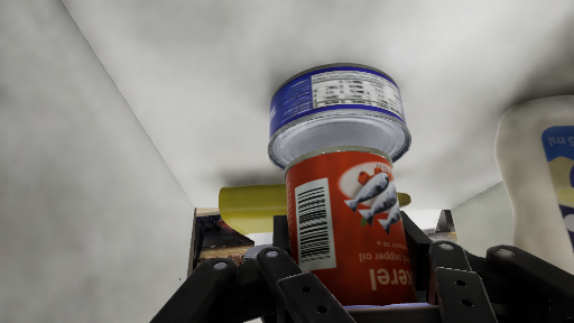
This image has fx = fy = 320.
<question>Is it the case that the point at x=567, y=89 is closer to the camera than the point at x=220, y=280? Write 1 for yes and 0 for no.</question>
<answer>0</answer>
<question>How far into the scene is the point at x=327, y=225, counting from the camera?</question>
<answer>127 mm.</answer>
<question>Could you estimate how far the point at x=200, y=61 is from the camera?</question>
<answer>172 mm.</answer>
